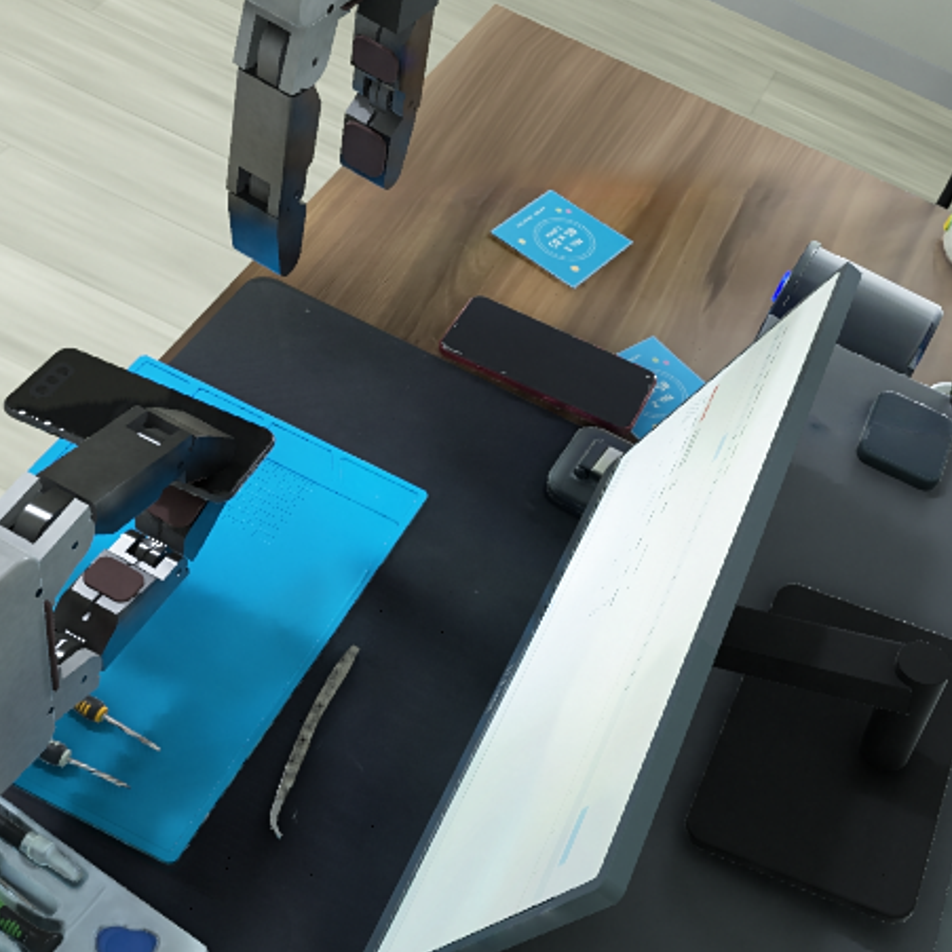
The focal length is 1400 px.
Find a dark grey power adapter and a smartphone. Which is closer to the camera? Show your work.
Dark grey power adapter: pixel (889, 435), depth ~ 87.3 cm
Smartphone: pixel (513, 340), depth ~ 109.0 cm
Depths: 87.3 < 109.0
Closer: dark grey power adapter
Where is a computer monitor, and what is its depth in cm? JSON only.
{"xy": [573, 811], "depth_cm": 58.3}
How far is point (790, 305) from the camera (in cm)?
94.8
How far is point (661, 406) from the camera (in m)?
1.097
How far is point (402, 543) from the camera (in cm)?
95.5
